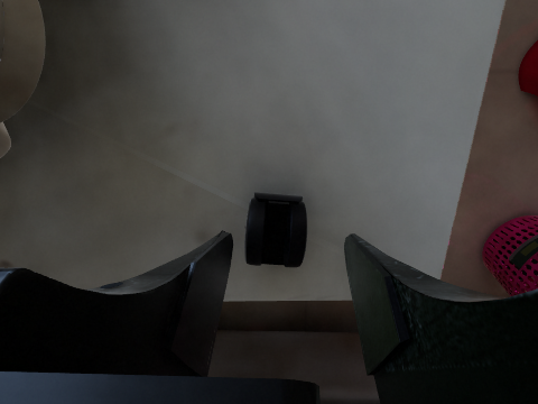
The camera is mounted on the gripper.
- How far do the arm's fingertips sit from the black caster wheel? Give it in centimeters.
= 1.7
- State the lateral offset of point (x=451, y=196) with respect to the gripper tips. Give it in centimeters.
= 12.0 right
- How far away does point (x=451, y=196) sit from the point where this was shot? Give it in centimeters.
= 19.6
